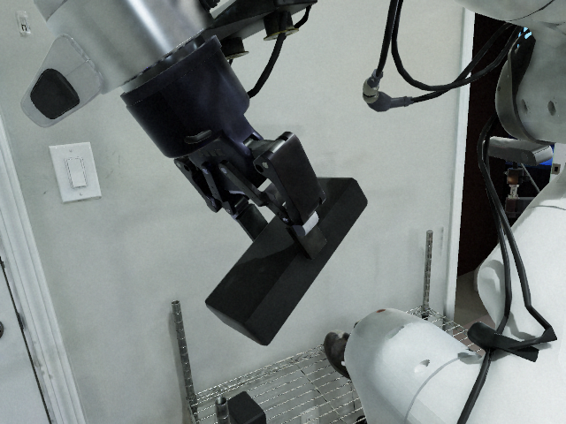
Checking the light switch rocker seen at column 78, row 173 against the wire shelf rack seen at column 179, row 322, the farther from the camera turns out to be the wire shelf rack.
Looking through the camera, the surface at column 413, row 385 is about 322 mm away.
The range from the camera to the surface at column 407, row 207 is 1362 mm.
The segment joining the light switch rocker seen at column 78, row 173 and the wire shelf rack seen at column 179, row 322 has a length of 439 mm.
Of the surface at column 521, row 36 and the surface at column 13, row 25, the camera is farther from the surface at column 13, row 25.
